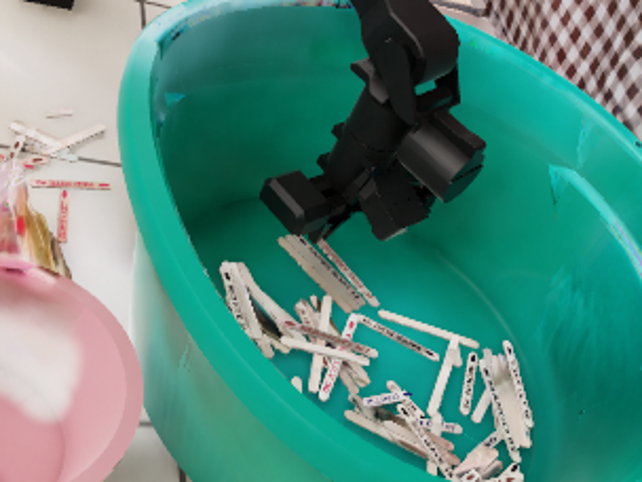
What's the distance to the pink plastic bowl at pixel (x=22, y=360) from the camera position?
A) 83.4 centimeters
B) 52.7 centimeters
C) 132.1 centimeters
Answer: A
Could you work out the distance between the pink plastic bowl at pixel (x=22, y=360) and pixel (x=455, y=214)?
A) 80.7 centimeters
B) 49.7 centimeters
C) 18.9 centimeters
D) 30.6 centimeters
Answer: B
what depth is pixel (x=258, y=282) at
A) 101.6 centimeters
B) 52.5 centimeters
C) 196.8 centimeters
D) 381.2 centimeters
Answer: A
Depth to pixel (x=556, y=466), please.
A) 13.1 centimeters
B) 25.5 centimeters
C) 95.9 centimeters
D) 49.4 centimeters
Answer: C
